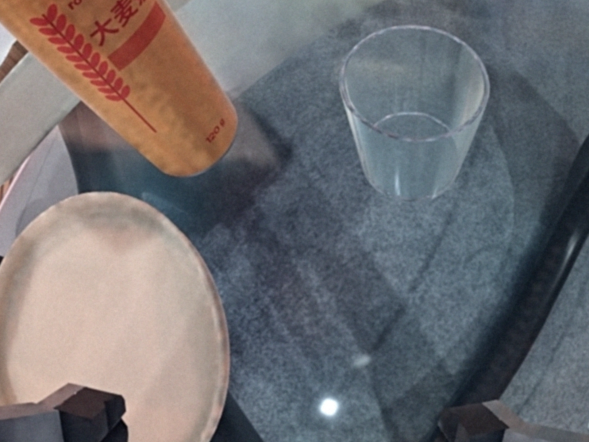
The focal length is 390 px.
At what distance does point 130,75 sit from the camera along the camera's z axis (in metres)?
0.150

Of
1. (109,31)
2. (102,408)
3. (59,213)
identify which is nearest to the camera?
(102,408)

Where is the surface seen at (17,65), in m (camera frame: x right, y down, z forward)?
(-0.207, -0.113, 0.219)

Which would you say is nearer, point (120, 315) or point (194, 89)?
point (194, 89)

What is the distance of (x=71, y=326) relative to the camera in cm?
21.7

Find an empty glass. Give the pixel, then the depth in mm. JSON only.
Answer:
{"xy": [400, 117], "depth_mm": 209}

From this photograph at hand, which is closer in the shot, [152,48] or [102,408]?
[102,408]

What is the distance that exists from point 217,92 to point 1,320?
235 millimetres

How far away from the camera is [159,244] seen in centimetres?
22.1

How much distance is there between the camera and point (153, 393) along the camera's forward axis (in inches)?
7.51

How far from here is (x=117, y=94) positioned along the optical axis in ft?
0.509

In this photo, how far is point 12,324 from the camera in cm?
22.9

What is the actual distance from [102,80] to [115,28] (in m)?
0.026

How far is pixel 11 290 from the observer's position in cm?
23.6

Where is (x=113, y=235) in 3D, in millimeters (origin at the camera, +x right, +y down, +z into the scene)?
(-117, 11, 231)

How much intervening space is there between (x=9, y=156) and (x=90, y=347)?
0.190m

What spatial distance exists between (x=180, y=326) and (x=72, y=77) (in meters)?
0.139

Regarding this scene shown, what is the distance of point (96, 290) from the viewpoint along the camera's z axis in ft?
0.725
